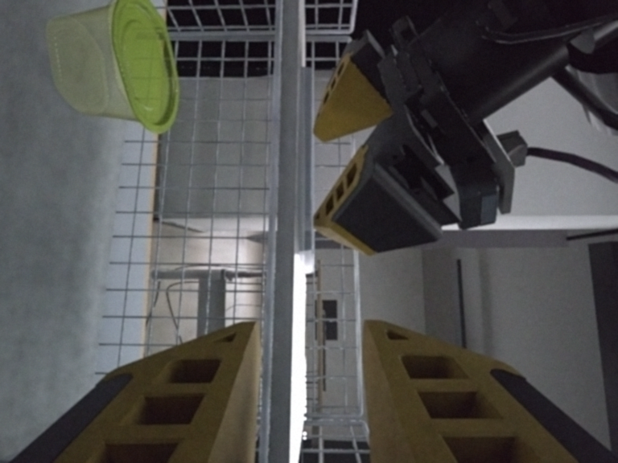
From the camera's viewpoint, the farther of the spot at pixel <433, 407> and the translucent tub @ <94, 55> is the translucent tub @ <94, 55>.
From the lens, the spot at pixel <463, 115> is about 16.3 centimeters away.
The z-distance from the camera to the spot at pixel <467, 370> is 6.4 centimeters.
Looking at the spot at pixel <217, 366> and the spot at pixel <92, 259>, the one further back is the spot at pixel <92, 259>.
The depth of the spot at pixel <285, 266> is 16.9 centimeters.
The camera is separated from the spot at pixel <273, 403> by 15.6 centimeters.
